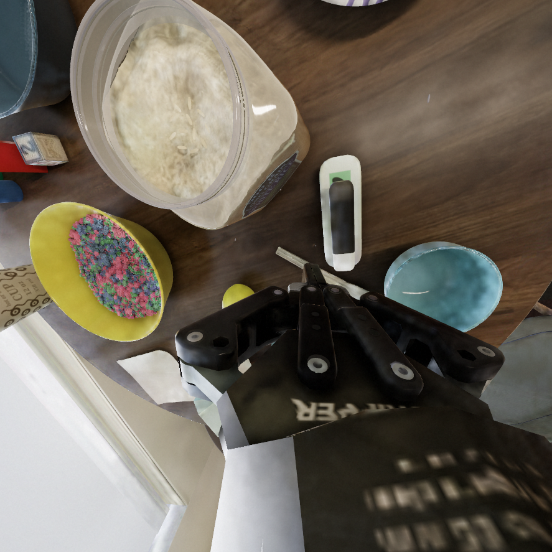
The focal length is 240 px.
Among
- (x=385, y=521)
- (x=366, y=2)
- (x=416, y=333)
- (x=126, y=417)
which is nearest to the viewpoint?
(x=385, y=521)

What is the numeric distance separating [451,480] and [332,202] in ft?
0.62

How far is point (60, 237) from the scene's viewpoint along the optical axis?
29.8 centimetres

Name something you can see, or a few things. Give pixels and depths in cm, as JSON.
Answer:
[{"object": "large jar", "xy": [282, 128], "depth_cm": 13.7}, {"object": "yellow bowl", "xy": [61, 263], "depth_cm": 31.2}]

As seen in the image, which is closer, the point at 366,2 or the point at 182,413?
the point at 366,2

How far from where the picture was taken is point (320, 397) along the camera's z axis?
0.220 ft

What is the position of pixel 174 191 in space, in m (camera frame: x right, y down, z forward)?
(-0.072, -0.058, 0.170)

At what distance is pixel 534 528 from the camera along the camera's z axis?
0.95 inches

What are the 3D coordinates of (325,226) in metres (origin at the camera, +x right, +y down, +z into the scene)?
(0.049, -0.049, 0.241)

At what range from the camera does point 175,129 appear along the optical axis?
15.0 centimetres

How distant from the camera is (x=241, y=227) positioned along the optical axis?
0.29m

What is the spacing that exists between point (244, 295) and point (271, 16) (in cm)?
25.7

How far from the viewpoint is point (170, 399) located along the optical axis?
1.447ft

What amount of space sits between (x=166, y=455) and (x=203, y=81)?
4.249 feet

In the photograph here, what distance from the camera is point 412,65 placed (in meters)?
0.21

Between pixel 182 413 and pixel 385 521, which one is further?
pixel 182 413

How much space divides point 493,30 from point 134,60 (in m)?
0.26

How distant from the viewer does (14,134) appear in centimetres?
30.8
